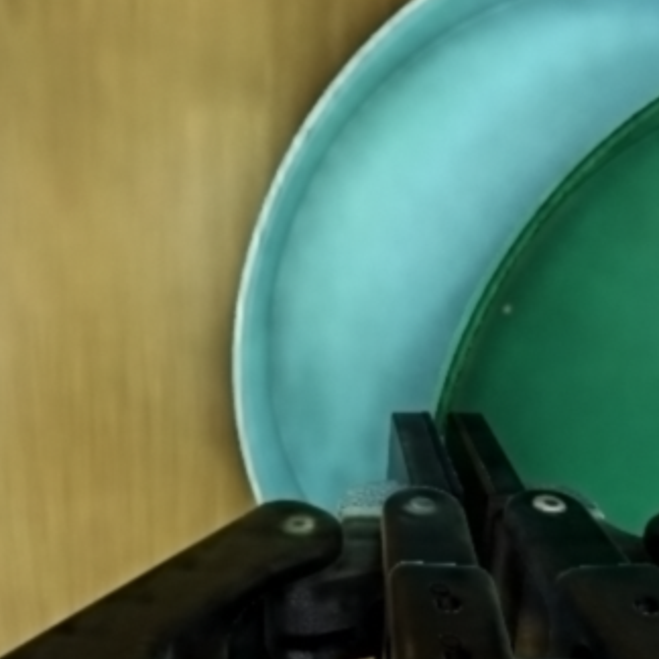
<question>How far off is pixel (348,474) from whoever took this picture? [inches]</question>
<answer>About 7.8 inches from the camera.</answer>
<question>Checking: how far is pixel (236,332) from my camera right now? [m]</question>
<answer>It's about 0.163 metres away.</answer>
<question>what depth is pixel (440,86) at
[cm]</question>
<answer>That's 18.3 centimetres.</answer>
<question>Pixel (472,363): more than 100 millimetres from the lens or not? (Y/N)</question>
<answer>Y</answer>
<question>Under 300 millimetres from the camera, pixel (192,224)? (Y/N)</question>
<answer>Y</answer>
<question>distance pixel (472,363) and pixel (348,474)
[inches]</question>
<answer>About 1.8 inches, straight-line.</answer>
